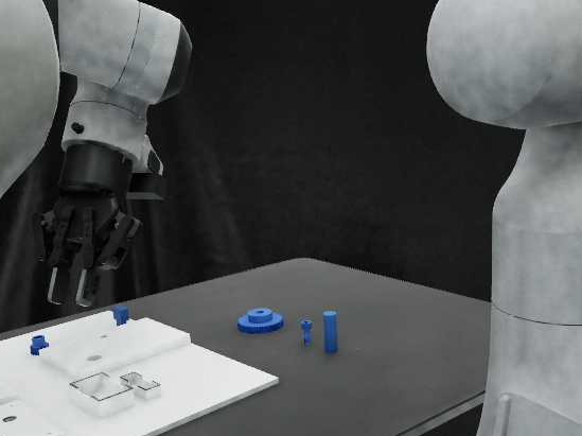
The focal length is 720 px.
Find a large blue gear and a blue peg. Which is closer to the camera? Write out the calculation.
Large blue gear: pixel (270, 323), depth ≈ 97.3 cm
Blue peg: pixel (329, 334), depth ≈ 87.5 cm
Compare the depths: 87.5 < 97.3
Closer: blue peg
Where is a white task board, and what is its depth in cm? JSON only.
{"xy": [161, 377], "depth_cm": 82.2}
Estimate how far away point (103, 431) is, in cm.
70.2
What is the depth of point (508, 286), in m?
0.535
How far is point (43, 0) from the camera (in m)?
0.690
